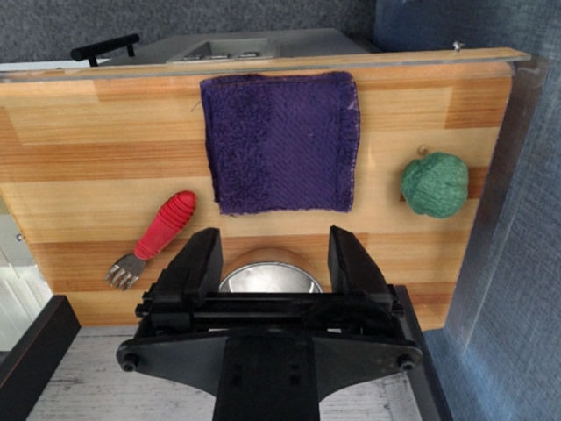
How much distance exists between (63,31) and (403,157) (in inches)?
32.61

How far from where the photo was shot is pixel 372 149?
0.893 feet

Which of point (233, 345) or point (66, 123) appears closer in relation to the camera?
point (233, 345)

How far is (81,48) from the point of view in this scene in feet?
1.17

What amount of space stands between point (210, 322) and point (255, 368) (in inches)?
1.46

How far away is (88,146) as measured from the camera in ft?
0.89

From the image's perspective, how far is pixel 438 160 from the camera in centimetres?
24.6

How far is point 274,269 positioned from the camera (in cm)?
33.3

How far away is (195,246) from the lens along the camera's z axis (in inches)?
6.12

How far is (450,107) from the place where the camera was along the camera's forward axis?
0.26m

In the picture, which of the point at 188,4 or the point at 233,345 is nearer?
the point at 233,345

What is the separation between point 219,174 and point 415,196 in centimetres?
14.8

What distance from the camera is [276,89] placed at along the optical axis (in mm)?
243

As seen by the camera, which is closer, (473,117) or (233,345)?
(233,345)

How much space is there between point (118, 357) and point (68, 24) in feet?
2.89

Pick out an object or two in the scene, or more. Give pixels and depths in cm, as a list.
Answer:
- fork [162, 233]: 29.4 cm

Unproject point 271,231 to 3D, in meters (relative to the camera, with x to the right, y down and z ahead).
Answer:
(-0.008, 0.018, 0.312)

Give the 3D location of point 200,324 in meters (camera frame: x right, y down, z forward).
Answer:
(-0.030, 0.043, 0.134)
